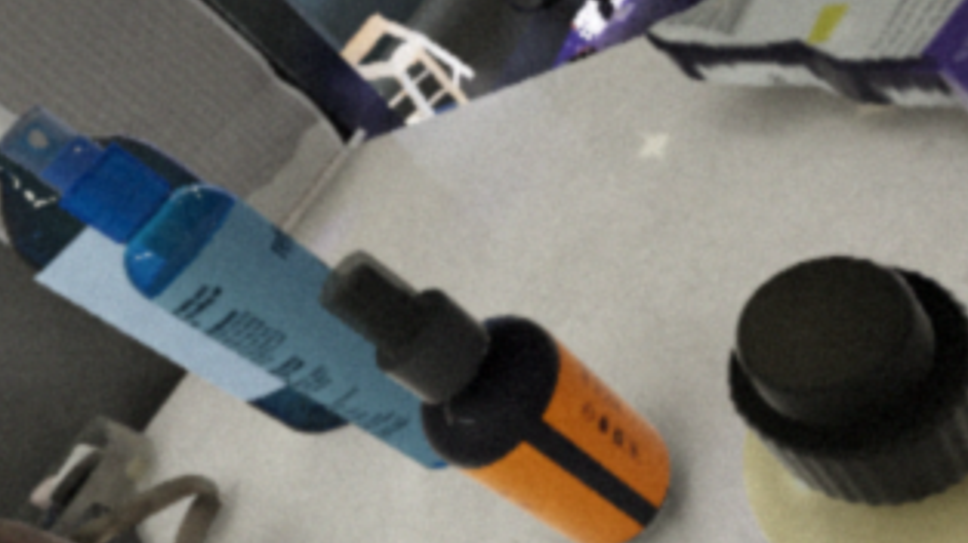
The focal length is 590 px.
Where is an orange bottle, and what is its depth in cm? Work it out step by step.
Position in the image: (571, 473)
Edge pixels: (508, 502), (600, 377)
Apparent span = √((600 - 508)² + (502 - 377)²) = 155 px
Physical span ≈ 4.4 cm
Distance from the camera = focal length · physical span / apparent span = 590 · 4.4 / 155 = 16.7 cm
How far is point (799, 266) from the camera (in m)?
0.072
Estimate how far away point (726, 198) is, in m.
0.257
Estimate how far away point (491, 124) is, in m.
0.489
